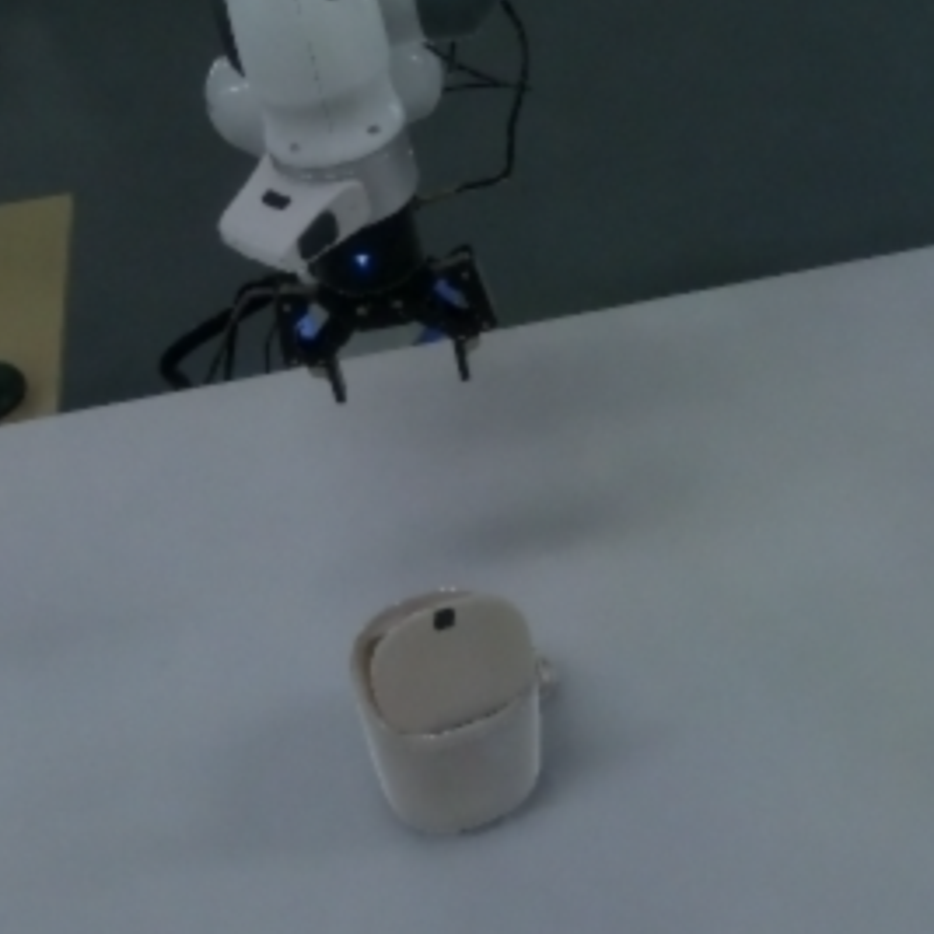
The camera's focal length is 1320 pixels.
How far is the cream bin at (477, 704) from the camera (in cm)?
100.4
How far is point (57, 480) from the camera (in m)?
1.347
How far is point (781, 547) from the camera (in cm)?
120.6
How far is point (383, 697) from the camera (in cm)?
89.7
